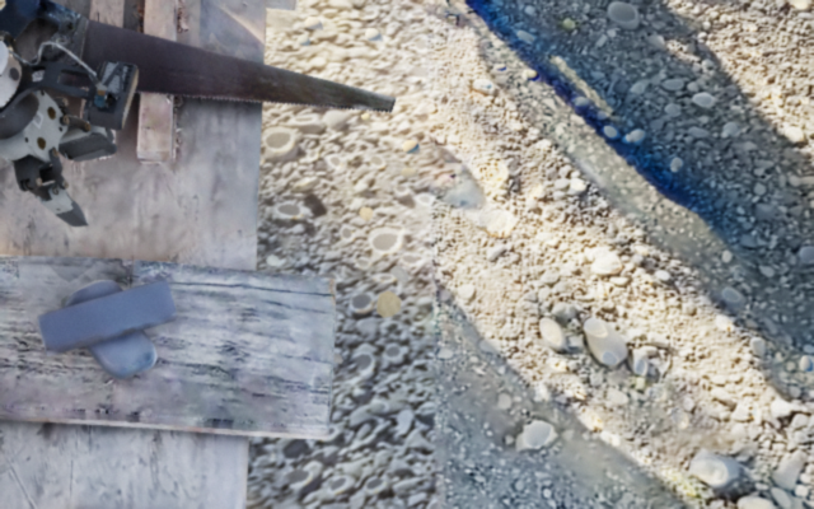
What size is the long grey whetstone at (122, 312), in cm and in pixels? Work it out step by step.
Real span: about 14.8 cm
Edge pixels: (42, 336), (172, 298)
Span in the image = sqrt((172 - 42)^2 + (336 - 298)^2) = 135 px
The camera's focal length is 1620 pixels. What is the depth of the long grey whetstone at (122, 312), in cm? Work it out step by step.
Distance = focal length * real span / span in the image = 1620 * 14.8 / 135 = 177.6 cm
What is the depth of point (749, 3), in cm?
322.9
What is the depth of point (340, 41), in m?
3.079
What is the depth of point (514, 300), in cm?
282.2
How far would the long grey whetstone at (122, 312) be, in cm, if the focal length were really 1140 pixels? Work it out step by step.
Distance = focal length * real span / span in the image = 1140 * 14.8 / 135 = 125.0 cm
